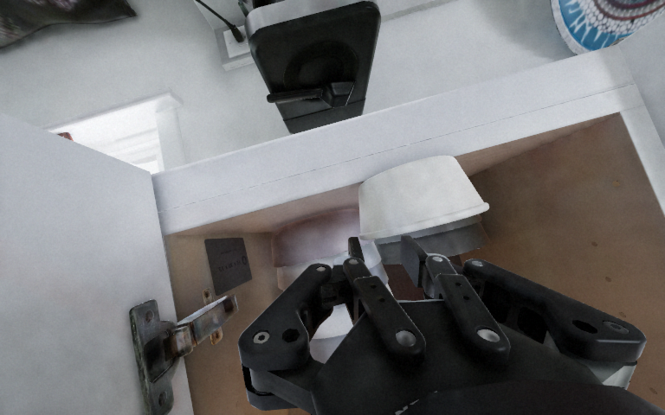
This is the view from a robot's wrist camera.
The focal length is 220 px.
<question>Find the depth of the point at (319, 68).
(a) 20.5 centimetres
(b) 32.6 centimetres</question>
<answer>(b) 32.6 centimetres</answer>
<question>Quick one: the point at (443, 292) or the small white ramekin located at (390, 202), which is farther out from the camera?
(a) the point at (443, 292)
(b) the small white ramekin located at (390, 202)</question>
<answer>(b) the small white ramekin located at (390, 202)</answer>
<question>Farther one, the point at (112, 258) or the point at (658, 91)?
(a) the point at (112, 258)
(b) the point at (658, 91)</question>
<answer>(b) the point at (658, 91)</answer>
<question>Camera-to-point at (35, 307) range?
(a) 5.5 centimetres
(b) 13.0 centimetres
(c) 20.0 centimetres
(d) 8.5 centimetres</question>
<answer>(d) 8.5 centimetres</answer>
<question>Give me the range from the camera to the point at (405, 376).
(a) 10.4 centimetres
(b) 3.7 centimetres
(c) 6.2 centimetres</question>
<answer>(c) 6.2 centimetres</answer>
